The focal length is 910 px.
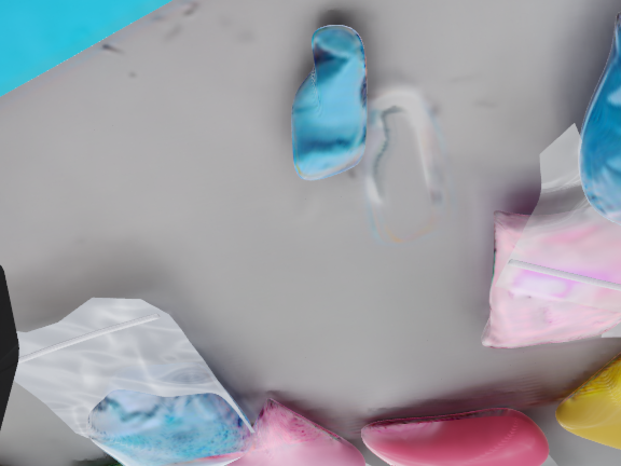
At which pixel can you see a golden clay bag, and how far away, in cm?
[610,408], 28.5 cm

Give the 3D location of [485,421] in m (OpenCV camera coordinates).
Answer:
(0.059, 0.063, 0.306)

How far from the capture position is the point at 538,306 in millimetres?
250

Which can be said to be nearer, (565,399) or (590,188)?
(590,188)

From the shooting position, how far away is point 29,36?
198 mm

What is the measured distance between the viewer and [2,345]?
11.4 centimetres

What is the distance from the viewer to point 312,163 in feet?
0.696

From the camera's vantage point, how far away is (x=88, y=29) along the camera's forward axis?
0.197 meters

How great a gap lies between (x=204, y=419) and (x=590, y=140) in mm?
157

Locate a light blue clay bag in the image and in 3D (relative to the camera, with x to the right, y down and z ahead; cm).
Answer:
(155,415), at (-4.9, 5.8, 29.1)

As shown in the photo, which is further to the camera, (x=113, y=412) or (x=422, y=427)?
(x=422, y=427)

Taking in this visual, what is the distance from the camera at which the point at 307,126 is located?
206 millimetres

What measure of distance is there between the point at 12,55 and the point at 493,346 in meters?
0.156

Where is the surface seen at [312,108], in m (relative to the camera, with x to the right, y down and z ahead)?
(0.000, -0.028, 0.202)

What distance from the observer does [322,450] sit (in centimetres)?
31.6

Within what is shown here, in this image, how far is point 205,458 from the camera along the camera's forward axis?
30.5cm

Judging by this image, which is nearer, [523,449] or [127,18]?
[127,18]

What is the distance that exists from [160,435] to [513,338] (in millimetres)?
117

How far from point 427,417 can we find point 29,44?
0.608 feet
